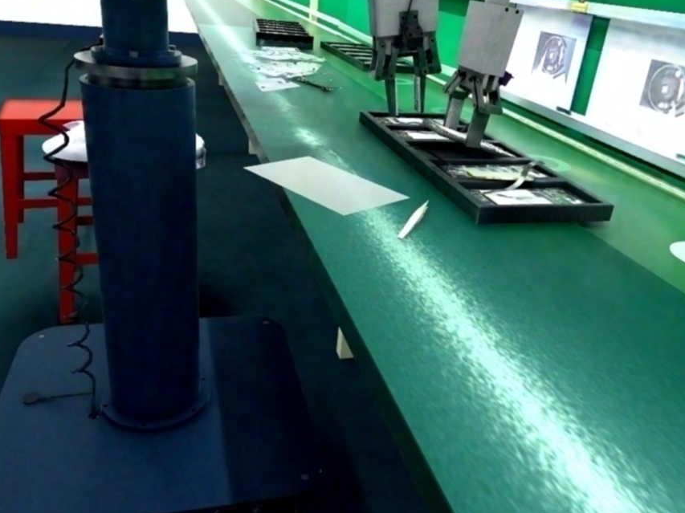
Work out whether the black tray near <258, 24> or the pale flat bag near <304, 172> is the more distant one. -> The black tray is further away.
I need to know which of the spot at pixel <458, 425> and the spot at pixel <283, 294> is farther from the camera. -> The spot at pixel <283, 294> lies farther out.
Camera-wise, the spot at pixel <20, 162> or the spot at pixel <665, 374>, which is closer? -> Closer: the spot at pixel <665, 374>
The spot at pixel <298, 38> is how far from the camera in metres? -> 2.05 m.
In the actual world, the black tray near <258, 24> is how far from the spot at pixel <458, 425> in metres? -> It's about 2.17 m.
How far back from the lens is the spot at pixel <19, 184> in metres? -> Roughly 2.25 m.
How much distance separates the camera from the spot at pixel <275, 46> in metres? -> 2.05 m or so.
